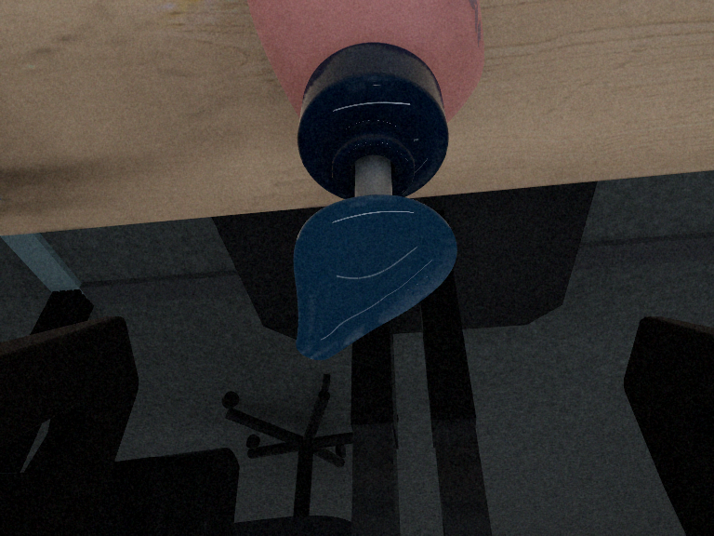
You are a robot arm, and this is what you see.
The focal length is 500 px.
I'm wondering how far the spot at pixel column 171, row 397 is from the pink pump bottle seen at column 368, row 136.
A) 190 centimeters B) 88 centimeters
Answer:
A
I'm wondering how far the spot at pixel column 668, row 228 is from the spot at pixel column 297, row 498.
A) 69 centimeters B) 35 centimeters C) 137 centimeters D) 18 centimeters
Answer:
C
I'm wondering how far the spot at pixel column 525, row 312 is from the spot at pixel column 693, row 367.
A) 98 centimeters B) 266 centimeters C) 60 centimeters D) 162 centimeters
Answer:
A
I'm wondering how far the spot at pixel column 152, row 23 is from the spot at pixel column 321, row 150.
A) 11 centimeters B) 16 centimeters C) 24 centimeters D) 36 centimeters
Answer:
B
Okay, the pink pump bottle seen at column 368, row 136 versus the spot at pixel column 668, row 228: which one's closer to the camera?
A) the pink pump bottle seen at column 368, row 136 B) the spot at pixel column 668, row 228
Answer:
A
Which one is closer to the lens, the spot at pixel column 693, row 367 or the spot at pixel column 297, row 498, in this image?
A) the spot at pixel column 693, row 367 B) the spot at pixel column 297, row 498
Answer:
A
